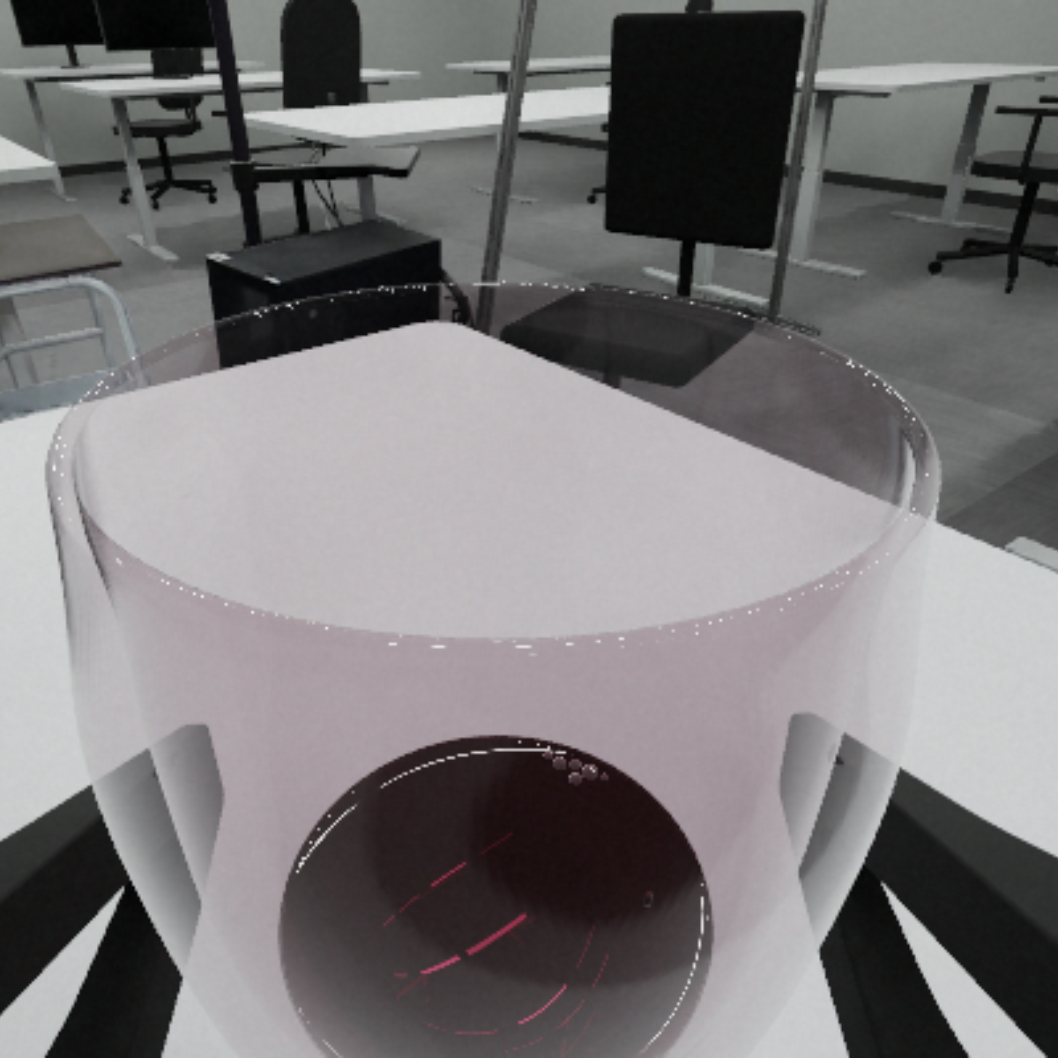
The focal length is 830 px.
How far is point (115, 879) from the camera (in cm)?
8.6
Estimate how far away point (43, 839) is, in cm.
7.8
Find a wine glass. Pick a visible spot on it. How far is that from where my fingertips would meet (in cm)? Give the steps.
Where the fingertips would meet: at (500, 754), depth ≈ 11.5 cm
Wine glass: at (347, 683), depth ≈ 4.5 cm
Ahead = object depth - fingertip depth = 4.5 - 11.5 = -7.0 cm
Right of the fingertips ≈ -0.7 cm
Down from the fingertips ≈ -2.3 cm
Straight-line distance = √(ahead² + right² + down²) = √((-7.0)² + (-0.7)² + (-2.3)²) = 7.4 cm
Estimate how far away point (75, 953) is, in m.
0.247
